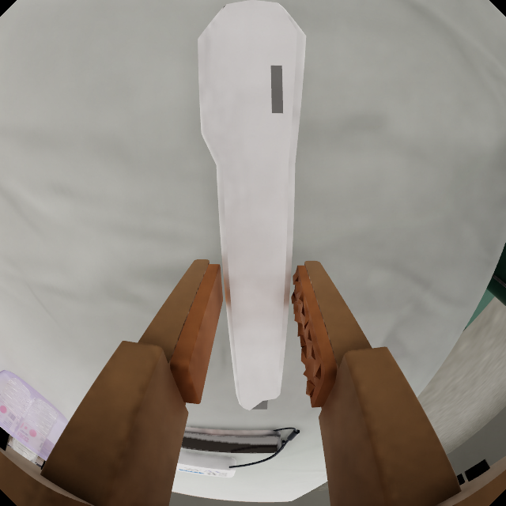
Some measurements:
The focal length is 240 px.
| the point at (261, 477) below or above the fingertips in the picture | Below |
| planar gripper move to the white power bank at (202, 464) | Left by 8.6 cm; down by 40.1 cm |
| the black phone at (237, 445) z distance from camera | 24.9 cm |
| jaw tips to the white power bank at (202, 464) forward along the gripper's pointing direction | 4.9 cm |
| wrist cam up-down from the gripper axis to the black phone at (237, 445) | Down by 30.6 cm |
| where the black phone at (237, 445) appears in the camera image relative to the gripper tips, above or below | Below |
